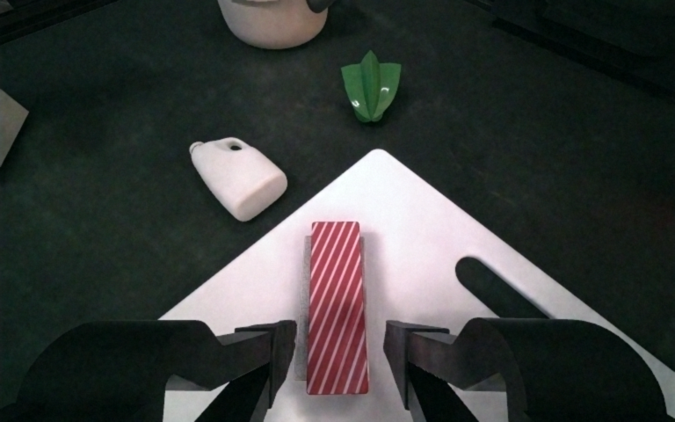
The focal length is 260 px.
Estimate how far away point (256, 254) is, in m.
0.164
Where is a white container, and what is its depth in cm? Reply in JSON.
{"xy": [234, 186], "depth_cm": 16.0}
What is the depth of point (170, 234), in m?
0.175
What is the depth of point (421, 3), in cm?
31.3
